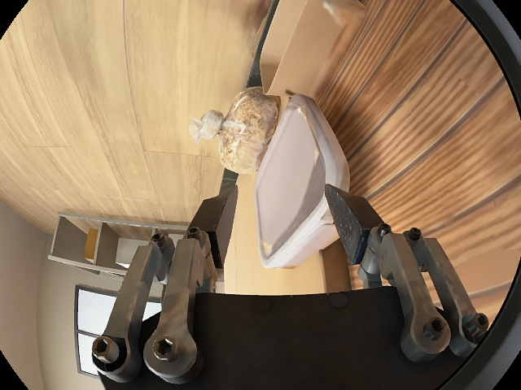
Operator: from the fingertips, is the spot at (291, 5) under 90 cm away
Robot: yes
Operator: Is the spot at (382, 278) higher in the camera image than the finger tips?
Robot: no
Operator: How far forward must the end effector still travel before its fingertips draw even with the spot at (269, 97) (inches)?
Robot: 14.4
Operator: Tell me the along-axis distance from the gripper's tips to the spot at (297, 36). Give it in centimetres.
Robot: 20.0
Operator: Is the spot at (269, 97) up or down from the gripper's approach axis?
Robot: up
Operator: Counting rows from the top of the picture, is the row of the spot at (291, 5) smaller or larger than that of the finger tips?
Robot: smaller
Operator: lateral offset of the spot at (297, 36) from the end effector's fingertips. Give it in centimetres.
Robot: right by 3.4
